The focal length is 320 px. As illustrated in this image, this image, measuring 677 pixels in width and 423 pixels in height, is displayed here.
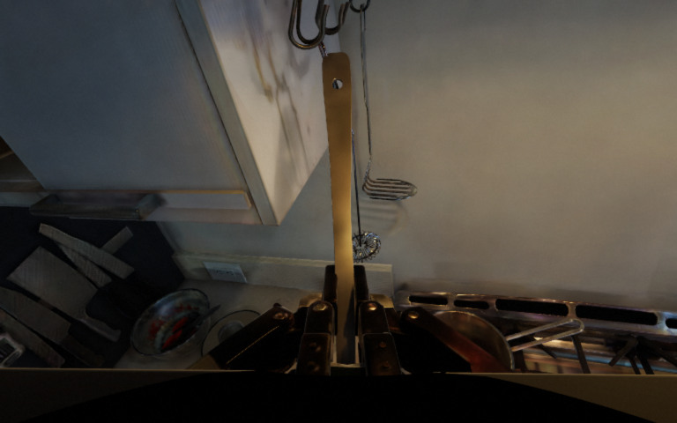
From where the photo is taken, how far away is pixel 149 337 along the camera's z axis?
2.761ft

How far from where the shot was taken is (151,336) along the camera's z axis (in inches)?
33.42

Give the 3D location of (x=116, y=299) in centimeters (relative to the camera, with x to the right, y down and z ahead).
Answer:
(-55.6, 22.0, 80.1)

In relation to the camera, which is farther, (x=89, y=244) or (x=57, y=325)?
(x=89, y=244)

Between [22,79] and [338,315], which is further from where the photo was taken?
[22,79]

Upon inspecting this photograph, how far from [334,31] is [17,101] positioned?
0.333 meters

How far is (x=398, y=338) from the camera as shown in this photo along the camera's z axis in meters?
0.142

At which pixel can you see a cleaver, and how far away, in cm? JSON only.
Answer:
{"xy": [59, 285], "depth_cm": 68.6}

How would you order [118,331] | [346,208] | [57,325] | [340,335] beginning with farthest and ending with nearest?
[118,331]
[57,325]
[346,208]
[340,335]

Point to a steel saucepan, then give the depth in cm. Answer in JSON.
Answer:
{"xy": [502, 351], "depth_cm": 56.9}

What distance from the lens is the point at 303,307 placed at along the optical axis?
15.8 cm

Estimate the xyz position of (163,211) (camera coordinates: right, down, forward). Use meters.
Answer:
(-0.207, -0.001, 0.378)

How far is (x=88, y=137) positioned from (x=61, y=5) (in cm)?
12.5

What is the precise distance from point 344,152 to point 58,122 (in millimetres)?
318

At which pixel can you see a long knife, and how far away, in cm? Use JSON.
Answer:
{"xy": [51, 233], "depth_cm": 67.1}

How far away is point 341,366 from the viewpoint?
0.121m

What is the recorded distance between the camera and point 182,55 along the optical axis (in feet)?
0.827

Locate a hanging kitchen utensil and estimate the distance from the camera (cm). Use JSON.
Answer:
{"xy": [367, 93], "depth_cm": 44.2}

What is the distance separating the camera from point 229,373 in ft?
0.052

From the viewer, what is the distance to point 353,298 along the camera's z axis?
173mm

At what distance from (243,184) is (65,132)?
0.662 ft
